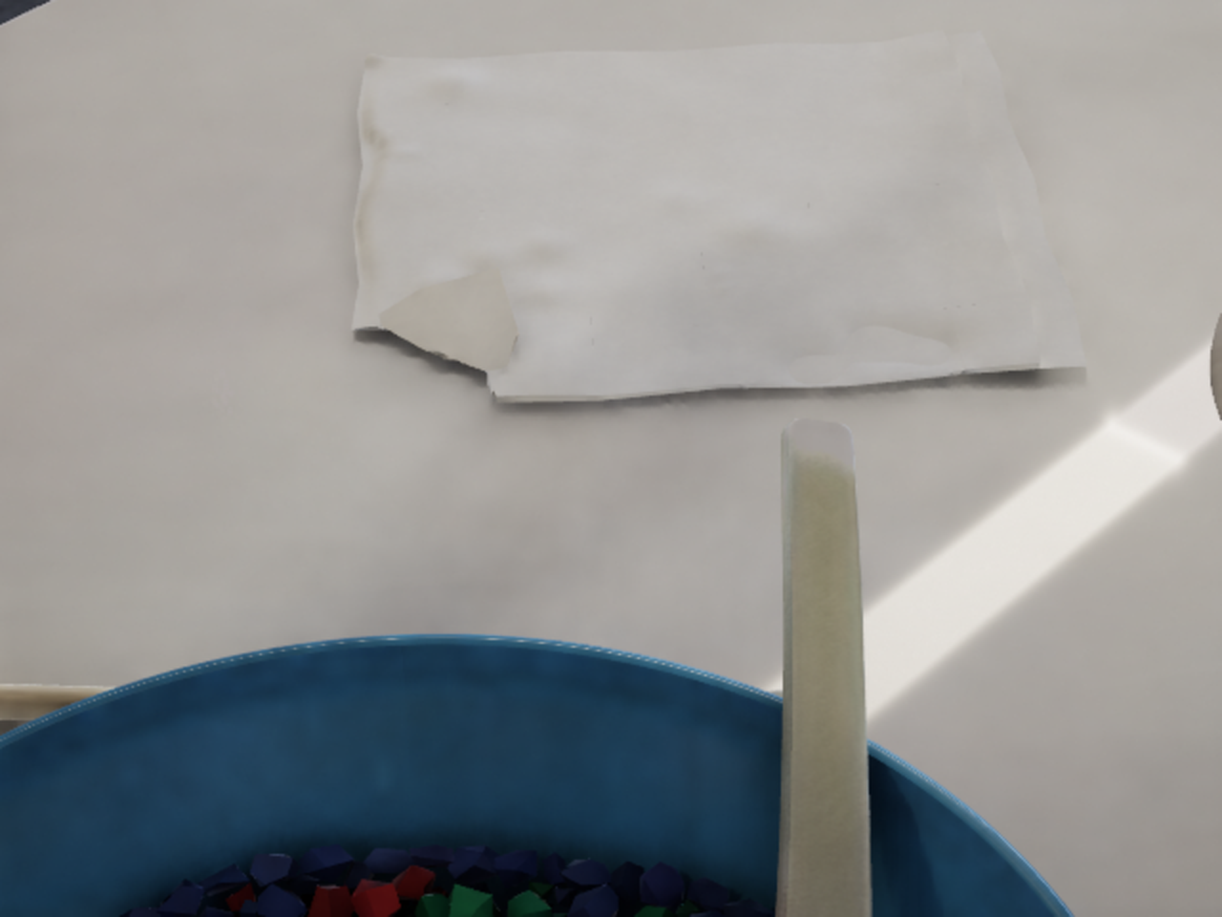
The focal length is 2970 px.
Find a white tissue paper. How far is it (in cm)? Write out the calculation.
Pixel: (568, 163)
Edges: (353, 232), (1038, 204)
Apparent span = √((1038 - 353)² + (232 - 204)²) = 686 px
Physical span ≈ 13.5 cm
Depth = focal length · physical span / apparent span = 2970 · 13.5 / 686 = 58.4 cm
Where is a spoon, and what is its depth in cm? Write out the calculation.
Pixel: (816, 734)
Edges: (782, 667), (864, 667)
Apparent span = 864 - 782 = 82 px
Physical span ≈ 1.1 cm
Depth = focal length · physical span / apparent span = 2970 · 1.1 / 82 = 39.8 cm
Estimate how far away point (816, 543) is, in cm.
38.4
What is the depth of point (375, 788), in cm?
39.8
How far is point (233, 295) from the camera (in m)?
0.573
